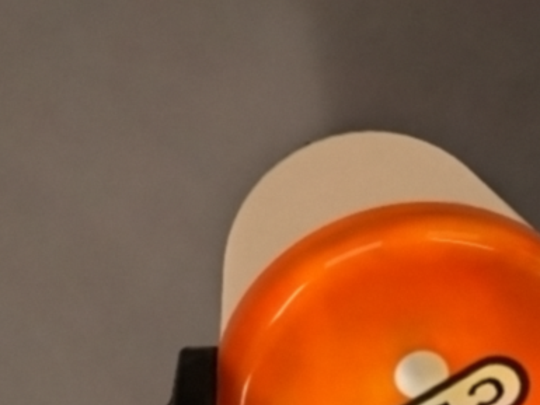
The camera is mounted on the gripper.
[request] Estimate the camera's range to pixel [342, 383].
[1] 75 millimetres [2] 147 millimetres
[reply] [2]
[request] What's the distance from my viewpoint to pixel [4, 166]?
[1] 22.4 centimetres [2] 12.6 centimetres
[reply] [1]
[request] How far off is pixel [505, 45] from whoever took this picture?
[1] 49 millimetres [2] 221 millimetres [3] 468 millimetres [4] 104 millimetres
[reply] [2]
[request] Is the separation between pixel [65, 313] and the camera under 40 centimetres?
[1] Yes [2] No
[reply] [1]
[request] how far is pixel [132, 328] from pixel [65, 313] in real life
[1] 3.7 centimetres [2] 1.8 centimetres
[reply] [2]
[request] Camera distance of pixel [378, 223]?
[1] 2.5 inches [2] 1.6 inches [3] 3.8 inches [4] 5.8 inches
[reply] [4]
